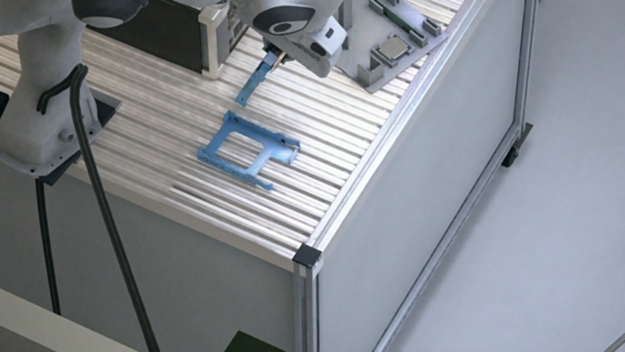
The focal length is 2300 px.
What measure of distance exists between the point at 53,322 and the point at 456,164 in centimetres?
193.7

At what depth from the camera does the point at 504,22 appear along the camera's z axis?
15.443 feet

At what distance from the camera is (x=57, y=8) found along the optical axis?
3.85 meters

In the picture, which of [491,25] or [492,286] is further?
[492,286]

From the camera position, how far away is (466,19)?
441.2 cm

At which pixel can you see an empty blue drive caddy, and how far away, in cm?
(267,137), 423.8 cm

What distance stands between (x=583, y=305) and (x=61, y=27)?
1.52 metres

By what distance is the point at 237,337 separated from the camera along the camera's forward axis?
296.3 cm

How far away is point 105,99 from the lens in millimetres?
4288

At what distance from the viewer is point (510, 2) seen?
15.391ft

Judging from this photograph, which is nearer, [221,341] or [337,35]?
[337,35]

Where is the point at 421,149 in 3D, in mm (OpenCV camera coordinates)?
(213, -52, 4495)

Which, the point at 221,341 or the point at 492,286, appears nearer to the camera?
the point at 221,341

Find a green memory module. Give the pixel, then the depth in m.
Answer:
(399,21), 4.381 m

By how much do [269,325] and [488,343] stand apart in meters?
0.77

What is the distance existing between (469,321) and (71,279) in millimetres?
918

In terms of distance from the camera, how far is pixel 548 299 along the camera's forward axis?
5.01 metres

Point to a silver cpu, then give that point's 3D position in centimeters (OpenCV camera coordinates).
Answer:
(393, 49), at (15.4, -23.9, 434.4)

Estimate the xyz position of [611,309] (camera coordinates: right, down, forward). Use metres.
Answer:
(0.650, 0.290, 4.990)

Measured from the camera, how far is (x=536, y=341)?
4.94 m
